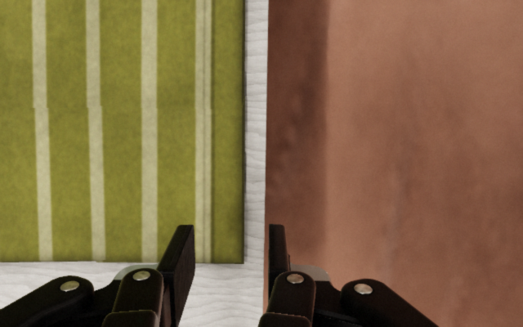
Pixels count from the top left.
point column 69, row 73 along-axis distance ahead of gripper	5 cm
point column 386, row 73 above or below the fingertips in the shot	Above
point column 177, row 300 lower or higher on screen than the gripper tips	Lower
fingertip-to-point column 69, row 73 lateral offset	Left by 8 cm
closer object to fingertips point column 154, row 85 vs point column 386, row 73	Point column 154, row 85
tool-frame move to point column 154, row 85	Left by 4 cm / up by 6 cm / forward by 5 cm
